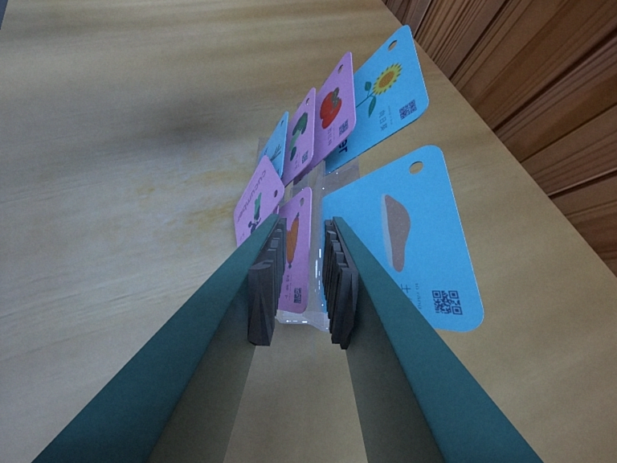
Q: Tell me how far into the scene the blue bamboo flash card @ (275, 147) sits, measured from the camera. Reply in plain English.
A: In this image, the depth of the blue bamboo flash card @ (275, 147) is roughly 18.1 cm.
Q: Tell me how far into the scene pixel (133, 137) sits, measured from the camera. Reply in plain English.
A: In this image, the depth of pixel (133, 137) is roughly 24.0 cm.
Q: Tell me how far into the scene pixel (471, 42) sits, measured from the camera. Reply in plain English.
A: In this image, the depth of pixel (471, 42) is roughly 28.8 cm.
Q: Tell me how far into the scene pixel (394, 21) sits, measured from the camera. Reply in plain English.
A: In this image, the depth of pixel (394, 21) is roughly 38.4 cm.
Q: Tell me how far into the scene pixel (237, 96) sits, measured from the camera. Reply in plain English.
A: In this image, the depth of pixel (237, 96) is roughly 27.8 cm.
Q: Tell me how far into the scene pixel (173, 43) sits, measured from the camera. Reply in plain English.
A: In this image, the depth of pixel (173, 43) is roughly 30.9 cm.
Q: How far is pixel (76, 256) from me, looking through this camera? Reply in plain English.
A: In camera coordinates, pixel (76, 256) has a depth of 18.7 cm.
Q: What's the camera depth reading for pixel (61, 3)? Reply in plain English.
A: The estimated depth of pixel (61, 3) from the camera is 32.3 cm.
